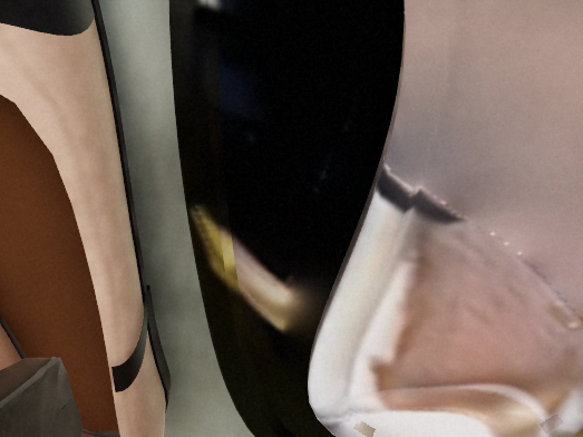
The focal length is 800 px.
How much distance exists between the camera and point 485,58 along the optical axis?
0.476ft

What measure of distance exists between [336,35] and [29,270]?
11.6 centimetres

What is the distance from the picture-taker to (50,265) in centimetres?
21.9

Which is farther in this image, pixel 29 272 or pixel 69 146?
pixel 29 272

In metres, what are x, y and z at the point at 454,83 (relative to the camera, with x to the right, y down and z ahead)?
(0.030, -0.025, 0.148)

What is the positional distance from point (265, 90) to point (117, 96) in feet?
0.165

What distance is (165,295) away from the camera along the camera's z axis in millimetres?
235

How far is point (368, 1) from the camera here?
0.148 meters

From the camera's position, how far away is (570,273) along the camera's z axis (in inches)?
6.93

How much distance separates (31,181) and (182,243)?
0.044 metres

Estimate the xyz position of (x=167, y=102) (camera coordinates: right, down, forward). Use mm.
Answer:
(-30, -29, 197)

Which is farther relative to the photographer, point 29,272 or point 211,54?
point 29,272

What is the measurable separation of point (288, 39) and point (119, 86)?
0.058m

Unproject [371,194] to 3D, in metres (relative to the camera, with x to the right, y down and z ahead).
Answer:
(0.017, -0.005, 0.167)

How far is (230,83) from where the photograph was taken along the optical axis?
0.161 meters

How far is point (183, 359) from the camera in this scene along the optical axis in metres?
0.250

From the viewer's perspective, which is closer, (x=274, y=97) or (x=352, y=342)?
(x=274, y=97)

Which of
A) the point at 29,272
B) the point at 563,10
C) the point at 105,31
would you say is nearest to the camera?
the point at 563,10

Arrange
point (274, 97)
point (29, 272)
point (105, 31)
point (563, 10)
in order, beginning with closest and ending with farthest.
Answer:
point (563, 10), point (274, 97), point (105, 31), point (29, 272)

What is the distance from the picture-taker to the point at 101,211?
182 millimetres

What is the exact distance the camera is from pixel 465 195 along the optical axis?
6.47 inches
